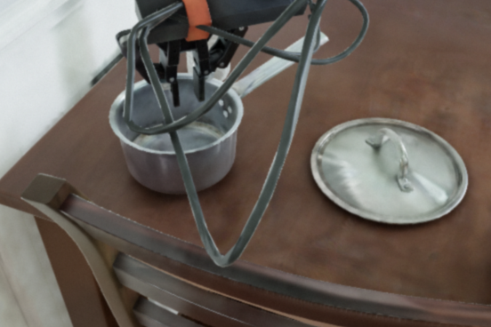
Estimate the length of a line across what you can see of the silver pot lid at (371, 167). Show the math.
True size ≈ 19.0 cm
Edges: (311, 155), (466, 186)
Size in pixels = √((466 − 311)² + (186 − 155)²) = 158 px
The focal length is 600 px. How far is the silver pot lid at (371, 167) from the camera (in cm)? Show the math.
Depth = focal length × true size ÷ size in pixels = 600 × 19.0 ÷ 158 = 72.2 cm
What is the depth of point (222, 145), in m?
0.676
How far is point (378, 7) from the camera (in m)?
1.063
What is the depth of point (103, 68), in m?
0.909
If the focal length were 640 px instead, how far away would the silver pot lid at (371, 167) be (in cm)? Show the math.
Depth = focal length × true size ÷ size in pixels = 640 × 19.0 ÷ 158 = 77.0 cm
